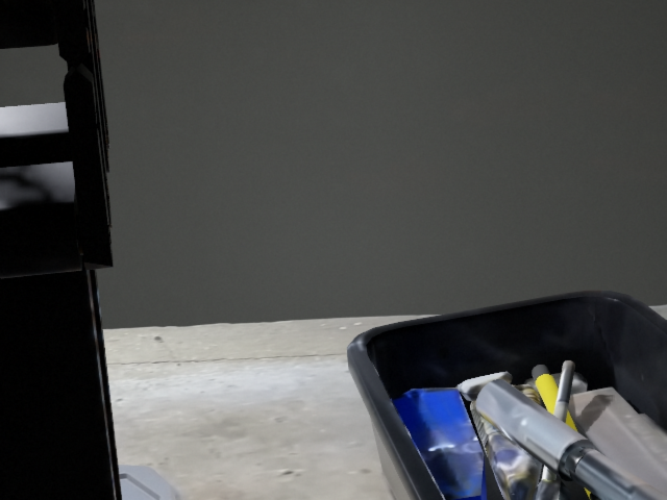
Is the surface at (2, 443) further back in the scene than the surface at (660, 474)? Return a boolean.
false

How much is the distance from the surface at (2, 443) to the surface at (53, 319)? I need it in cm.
2.5 centimeters

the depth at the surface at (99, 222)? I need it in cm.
16.8 centimeters

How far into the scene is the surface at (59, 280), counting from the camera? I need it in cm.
19.2 centimeters

